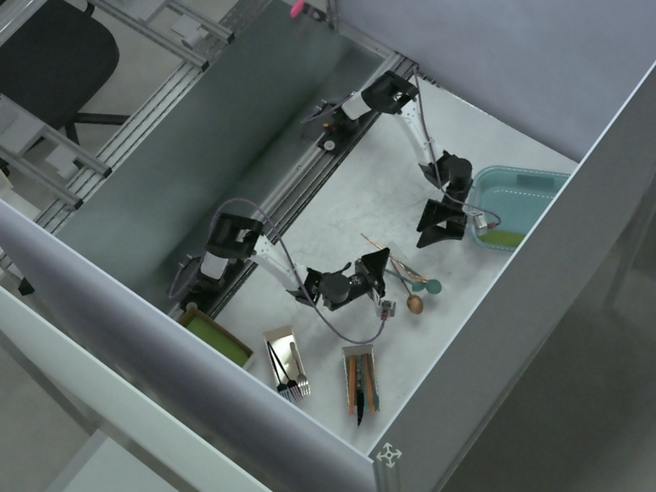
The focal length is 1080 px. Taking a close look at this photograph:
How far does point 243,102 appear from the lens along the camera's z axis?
3.175 meters

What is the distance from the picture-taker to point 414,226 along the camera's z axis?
2956 mm

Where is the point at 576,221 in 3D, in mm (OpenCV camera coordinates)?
(511, -51, 2226)

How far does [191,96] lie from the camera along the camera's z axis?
10.490ft

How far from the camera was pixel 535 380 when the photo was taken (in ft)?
11.593

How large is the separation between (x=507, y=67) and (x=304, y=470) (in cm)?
126.0

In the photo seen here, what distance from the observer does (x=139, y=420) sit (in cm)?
221.6

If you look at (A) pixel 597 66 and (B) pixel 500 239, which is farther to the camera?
(B) pixel 500 239

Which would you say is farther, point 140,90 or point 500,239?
point 140,90

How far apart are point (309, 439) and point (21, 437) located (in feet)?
6.362

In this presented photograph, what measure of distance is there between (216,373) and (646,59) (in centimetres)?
125.2

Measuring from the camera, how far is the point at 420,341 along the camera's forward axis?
2.811 meters

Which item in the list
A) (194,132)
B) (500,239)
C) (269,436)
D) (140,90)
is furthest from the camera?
(140,90)

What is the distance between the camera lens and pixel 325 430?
1773mm

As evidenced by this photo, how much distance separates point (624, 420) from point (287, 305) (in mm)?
1264

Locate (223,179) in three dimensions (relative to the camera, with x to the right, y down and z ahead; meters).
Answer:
(-0.297, -0.188, 3.066)

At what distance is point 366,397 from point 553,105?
93.0cm

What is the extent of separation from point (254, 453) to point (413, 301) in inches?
22.51

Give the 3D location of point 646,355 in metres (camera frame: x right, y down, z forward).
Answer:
(1.044, 0.358, 3.541)

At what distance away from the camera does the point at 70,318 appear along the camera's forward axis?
107.46 inches

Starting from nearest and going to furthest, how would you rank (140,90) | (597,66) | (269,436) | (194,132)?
(269,436) < (597,66) < (194,132) < (140,90)

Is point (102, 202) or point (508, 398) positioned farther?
point (508, 398)

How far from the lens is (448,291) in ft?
9.403
